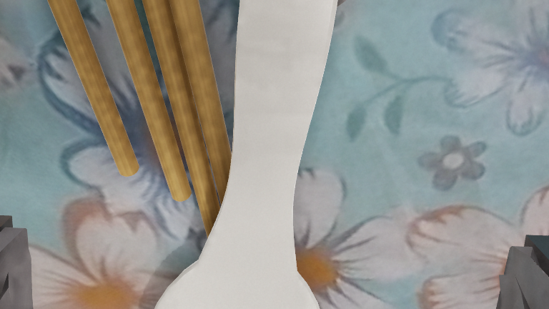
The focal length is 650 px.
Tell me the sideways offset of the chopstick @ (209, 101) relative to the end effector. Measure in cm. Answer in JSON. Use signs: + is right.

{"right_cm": -1.5}

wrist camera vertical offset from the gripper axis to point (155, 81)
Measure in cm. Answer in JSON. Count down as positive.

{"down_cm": -0.6}

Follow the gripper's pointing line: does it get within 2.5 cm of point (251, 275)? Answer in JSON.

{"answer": false}

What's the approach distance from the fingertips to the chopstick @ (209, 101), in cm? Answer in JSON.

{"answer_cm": 9.7}

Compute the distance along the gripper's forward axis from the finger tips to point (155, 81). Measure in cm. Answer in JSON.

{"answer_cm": 9.8}

